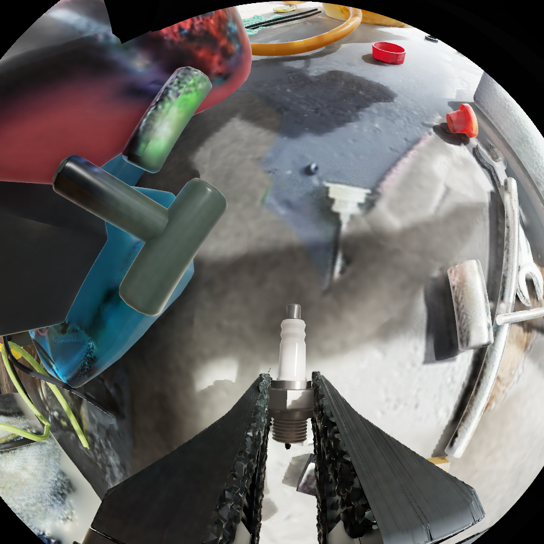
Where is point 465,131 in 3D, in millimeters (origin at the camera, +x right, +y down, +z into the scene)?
(164, -122, 135)

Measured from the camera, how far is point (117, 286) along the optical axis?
11.3 centimetres

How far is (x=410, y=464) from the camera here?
1.19 inches

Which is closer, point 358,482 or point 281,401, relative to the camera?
point 358,482

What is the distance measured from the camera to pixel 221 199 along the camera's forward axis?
7.7 cm

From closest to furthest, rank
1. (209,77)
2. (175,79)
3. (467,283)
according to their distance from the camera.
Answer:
(175,79)
(209,77)
(467,283)

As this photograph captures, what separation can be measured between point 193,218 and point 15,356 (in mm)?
271

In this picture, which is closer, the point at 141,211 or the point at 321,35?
the point at 141,211

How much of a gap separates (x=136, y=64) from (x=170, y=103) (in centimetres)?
1.9

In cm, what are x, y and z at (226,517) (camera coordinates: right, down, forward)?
(-0.8, 4.0, 2.4)

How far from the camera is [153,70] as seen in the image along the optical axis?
0.177 feet

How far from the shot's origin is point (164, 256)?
71 millimetres

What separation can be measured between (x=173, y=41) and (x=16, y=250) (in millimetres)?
89

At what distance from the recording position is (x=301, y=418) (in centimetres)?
7.6

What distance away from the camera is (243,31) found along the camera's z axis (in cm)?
7.8

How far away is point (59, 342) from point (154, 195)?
0.121 meters

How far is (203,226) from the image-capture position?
0.076m
